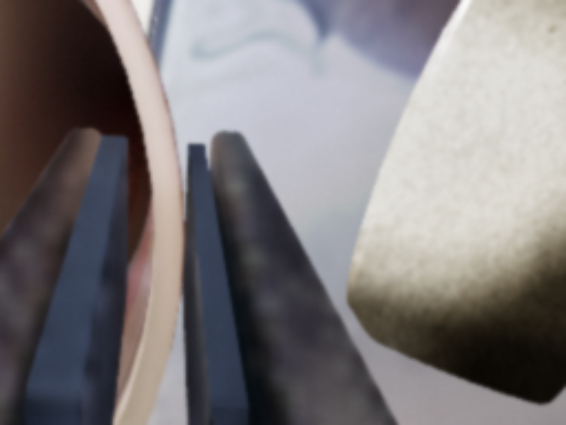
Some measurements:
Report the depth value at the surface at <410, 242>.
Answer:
I'd say 168 mm.
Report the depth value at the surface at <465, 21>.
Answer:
I'd say 156 mm.
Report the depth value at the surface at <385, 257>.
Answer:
I'd say 166 mm.
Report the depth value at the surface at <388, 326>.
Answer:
I'd say 167 mm.
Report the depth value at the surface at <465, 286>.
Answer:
I'd say 180 mm.
